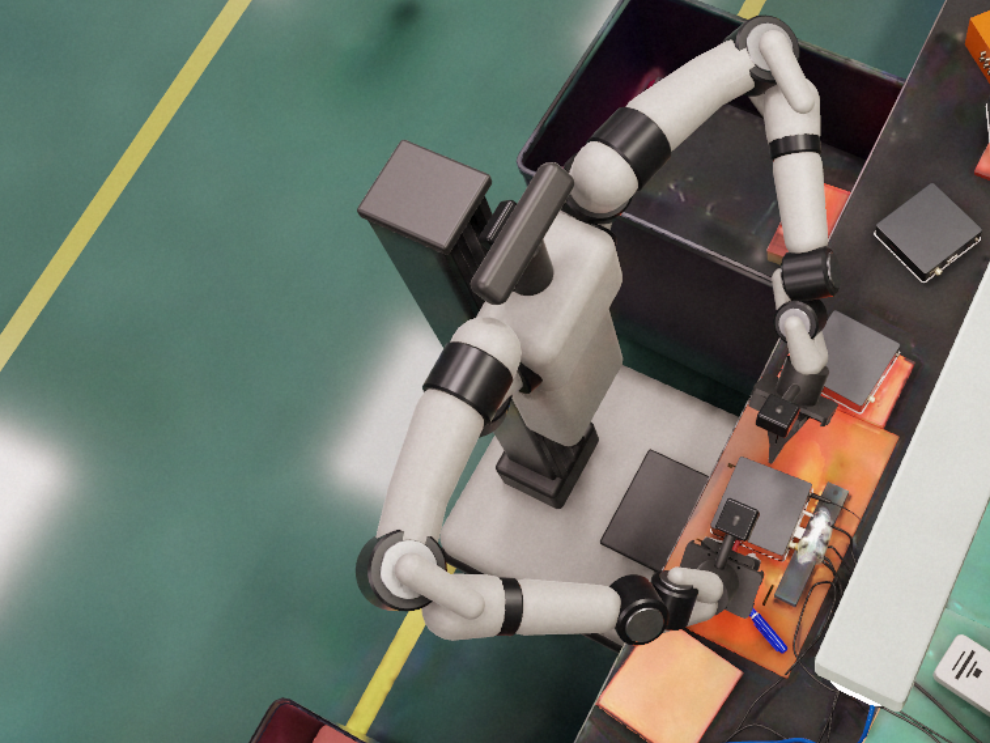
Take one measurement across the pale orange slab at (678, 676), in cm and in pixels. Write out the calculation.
True span ≈ 14.1 cm
Opposite edges: (638, 734), (702, 643)
Apparent span = √((702 − 638)² + (734 − 643)²) = 111 px
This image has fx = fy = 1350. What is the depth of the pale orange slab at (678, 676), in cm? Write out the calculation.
Depth = focal length × true span / apparent span = 1350 × 14.1 / 111 = 171.5 cm
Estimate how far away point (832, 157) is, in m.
2.44
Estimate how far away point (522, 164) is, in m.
2.22
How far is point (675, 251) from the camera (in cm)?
217.1
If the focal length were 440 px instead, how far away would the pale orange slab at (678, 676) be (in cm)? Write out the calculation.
Depth = focal length × true span / apparent span = 440 × 14.1 / 111 = 55.9 cm
